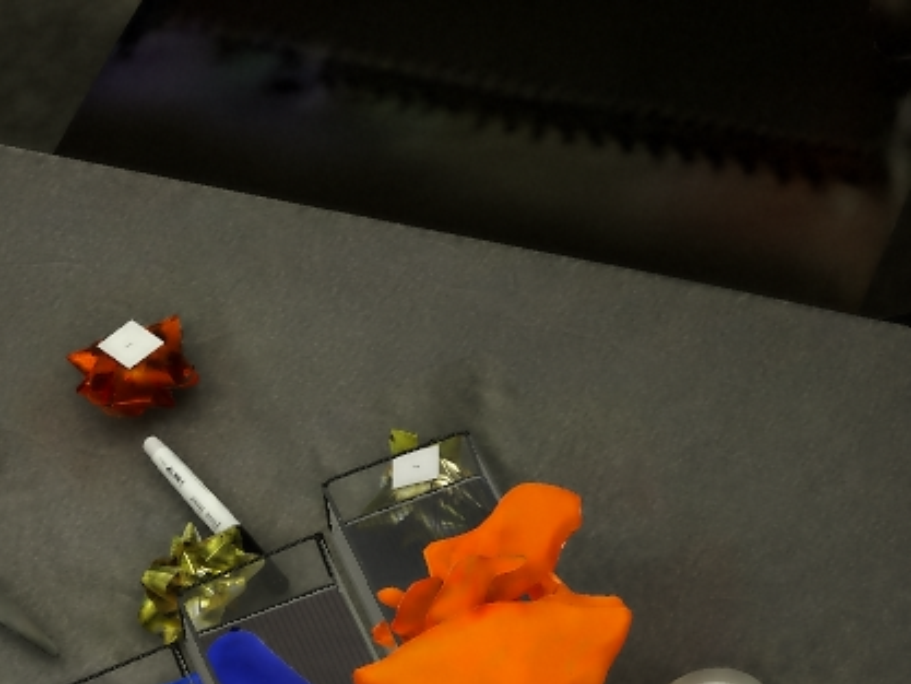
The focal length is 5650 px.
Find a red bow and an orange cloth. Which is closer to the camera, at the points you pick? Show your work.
Red bow: at (151, 363), depth ~ 274.6 cm
Orange cloth: at (455, 669), depth ~ 240.8 cm
Compare the depths: 240.8 < 274.6
Closer to the camera: orange cloth
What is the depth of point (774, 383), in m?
2.690
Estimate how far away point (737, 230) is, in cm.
314.3
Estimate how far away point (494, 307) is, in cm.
276.6
